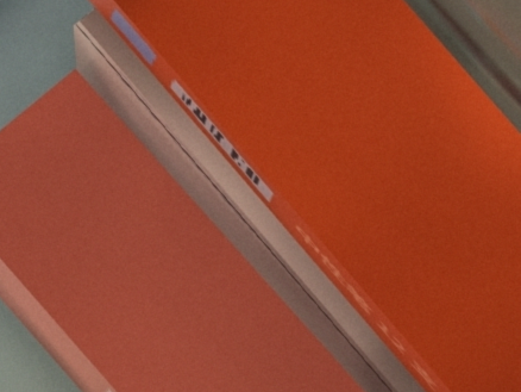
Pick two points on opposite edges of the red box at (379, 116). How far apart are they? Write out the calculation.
Actual size: about 6.6 cm
Opposite edges: (271, 211), (451, 55)
Size in the image = sqrt((451 - 271)^2 + (211 - 55)^2) = 238 px
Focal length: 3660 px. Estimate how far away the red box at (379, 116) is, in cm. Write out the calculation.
Distance from the camera = focal length * actual size / size in the image = 3660 * 6.6 / 238 = 101.5 cm
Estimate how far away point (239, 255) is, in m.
1.02
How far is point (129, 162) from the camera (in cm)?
103.1
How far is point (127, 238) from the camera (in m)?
1.02
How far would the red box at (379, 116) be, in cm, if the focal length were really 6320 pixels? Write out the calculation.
Distance from the camera = focal length * actual size / size in the image = 6320 * 6.6 / 238 = 175.3 cm
